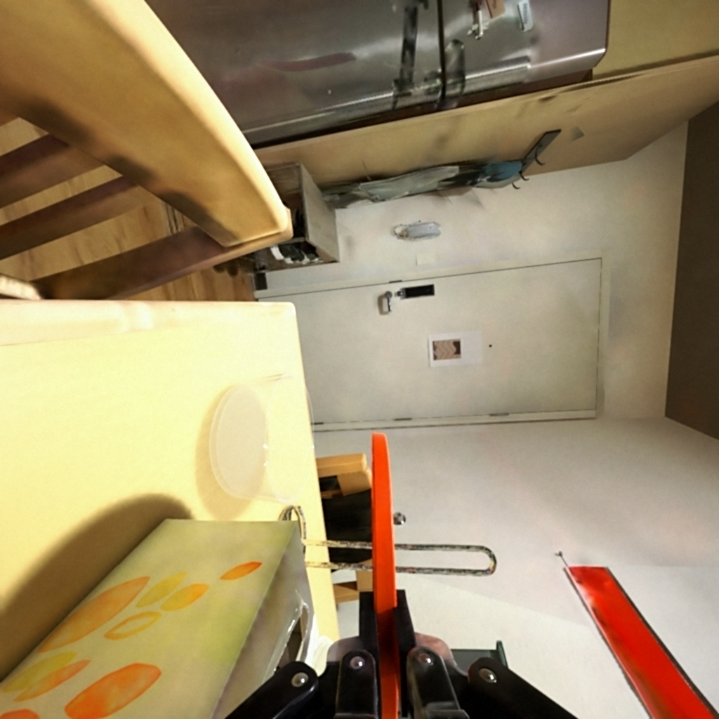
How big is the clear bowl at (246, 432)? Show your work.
Real size ≈ 13.1 cm
Edge pixels: (261, 377), (261, 501)
Size in the image = 501 - 377 = 124 px
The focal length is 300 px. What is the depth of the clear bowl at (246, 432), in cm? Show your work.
Depth = focal length · real size / size in the image = 300 · 13.1 / 124 = 31.7 cm
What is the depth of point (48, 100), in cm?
14.9
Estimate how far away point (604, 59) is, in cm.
114.2
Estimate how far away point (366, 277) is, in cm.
192.4
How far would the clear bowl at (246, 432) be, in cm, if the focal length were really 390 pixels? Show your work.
Depth = focal length · real size / size in the image = 390 · 13.1 / 124 = 41.2 cm
